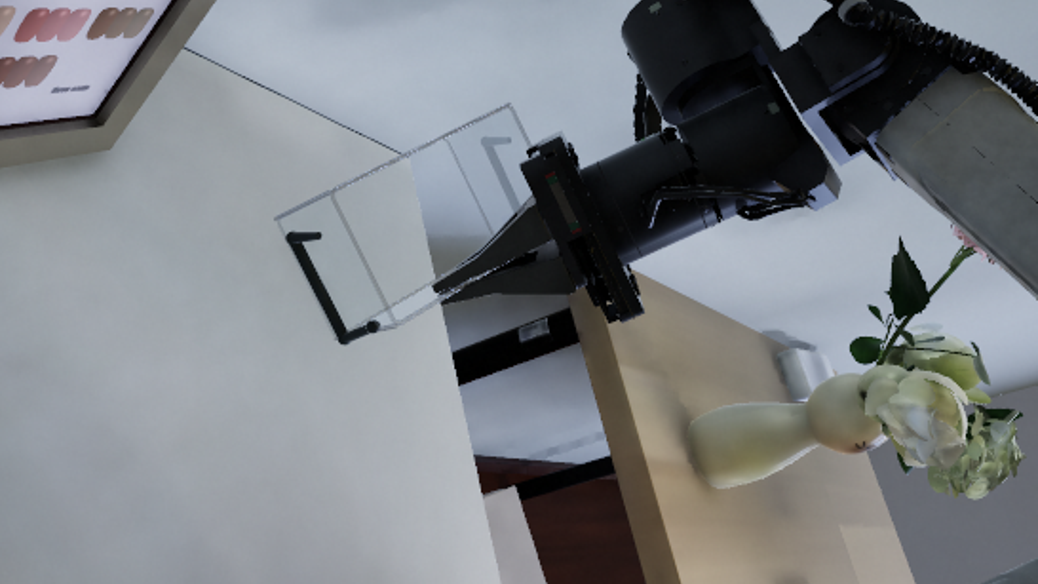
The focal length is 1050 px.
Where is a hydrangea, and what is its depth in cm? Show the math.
Position in the image: (983, 428)
Edges: (954, 497), (1014, 409)
Size in the image = √((1014 − 954)² + (497 − 409)²) = 107 px
Actual size ≈ 11.0 cm
Distance = focal length × actual size / size in the image = 1050 × 11.0 / 107 = 107.9 cm
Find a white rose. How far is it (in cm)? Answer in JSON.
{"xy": [917, 404], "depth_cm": 89.8}
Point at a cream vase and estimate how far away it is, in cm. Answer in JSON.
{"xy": [719, 442], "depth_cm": 110.0}
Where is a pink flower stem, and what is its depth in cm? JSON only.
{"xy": [905, 271], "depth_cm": 101.9}
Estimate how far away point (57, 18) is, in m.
0.42
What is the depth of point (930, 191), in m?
0.48
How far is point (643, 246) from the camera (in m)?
0.54
